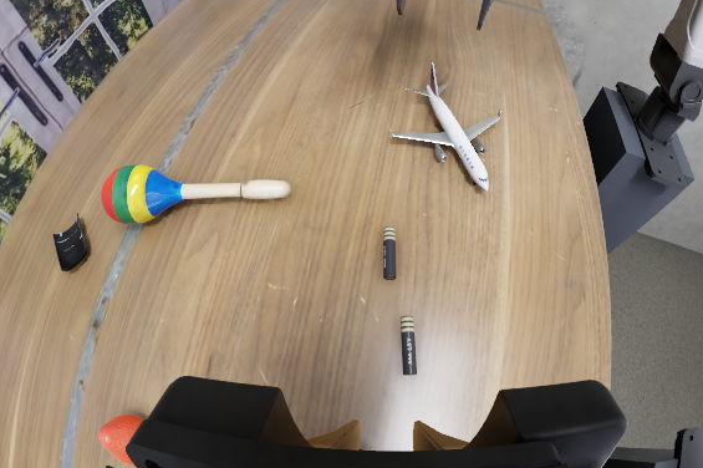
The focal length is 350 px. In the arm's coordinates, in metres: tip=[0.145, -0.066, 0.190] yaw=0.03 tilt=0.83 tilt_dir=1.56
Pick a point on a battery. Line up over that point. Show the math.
Battery: pixel (388, 273)
Where the gripper would land: (380, 419)
Gap right in the image ~ 0.004 m
Gap up in the image ~ 0.109 m
Image right, in the arm's axes = (cos(yaw), sin(yaw)) = (cos(0.03), sin(0.03)) = (1.000, 0.030)
Image up, in the arm's axes = (-sin(yaw), cos(yaw)) = (-0.030, 1.000)
Move = gap right * image right + gap up * image up = 0.004 * (1.000, 0.030) + 0.109 * (-0.030, 1.000) = (0.001, 0.109) m
Goal = tip + move = (0.145, -0.066) + (0.001, 0.109) = (0.146, 0.043) m
Distance to move = sqrt(0.001**2 + 0.109**2) = 0.109 m
Lined up to begin with (within 0.02 m)? 0.109 >= 0.02, so no
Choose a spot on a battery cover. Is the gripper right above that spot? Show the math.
Battery cover: pixel (74, 252)
Where the gripper would land: (380, 419)
Gap right in the image ~ -0.332 m
Gap up in the image ~ 0.122 m
Image right, in the arm's axes = (cos(yaw), sin(yaw)) = (cos(0.03), sin(0.03)) = (1.000, 0.030)
Image up, in the arm's axes = (-sin(yaw), cos(yaw)) = (-0.030, 1.000)
Move = gap right * image right + gap up * image up = -0.332 * (1.000, 0.030) + 0.122 * (-0.030, 1.000) = (-0.336, 0.112) m
Goal = tip + move = (0.145, -0.066) + (-0.336, 0.112) = (-0.191, 0.046) m
Distance to move = sqrt((-0.336)**2 + 0.112**2) = 0.354 m
Lined up (within 0.02 m)? 0.354 >= 0.02, so no
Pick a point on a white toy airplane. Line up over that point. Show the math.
White toy airplane: pixel (469, 161)
Where the gripper would land: (380, 419)
Gap right in the image ~ 0.078 m
Gap up in the image ~ 0.216 m
Image right, in the arm's axes = (cos(yaw), sin(yaw)) = (cos(0.03), sin(0.03)) = (1.000, 0.030)
Image up, in the arm's axes = (-sin(yaw), cos(yaw)) = (-0.030, 1.000)
Move = gap right * image right + gap up * image up = 0.078 * (1.000, 0.030) + 0.216 * (-0.030, 1.000) = (0.072, 0.218) m
Goal = tip + move = (0.145, -0.066) + (0.072, 0.218) = (0.217, 0.152) m
Distance to move = sqrt(0.072**2 + 0.218**2) = 0.230 m
Lined up to begin with (within 0.02 m)? 0.230 >= 0.02, so no
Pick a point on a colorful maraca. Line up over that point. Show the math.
Colorful maraca: pixel (136, 199)
Where the gripper would land: (380, 419)
Gap right in the image ~ -0.218 m
Gap up in the image ~ 0.157 m
Image right, in the arm's axes = (cos(yaw), sin(yaw)) = (cos(0.03), sin(0.03)) = (1.000, 0.030)
Image up, in the arm's axes = (-sin(yaw), cos(yaw)) = (-0.030, 1.000)
Move = gap right * image right + gap up * image up = -0.218 * (1.000, 0.030) + 0.157 * (-0.030, 1.000) = (-0.223, 0.150) m
Goal = tip + move = (0.145, -0.066) + (-0.223, 0.150) = (-0.078, 0.084) m
Distance to move = sqrt((-0.223)**2 + 0.150**2) = 0.269 m
Lined up to begin with (within 0.02 m)? 0.269 >= 0.02, so no
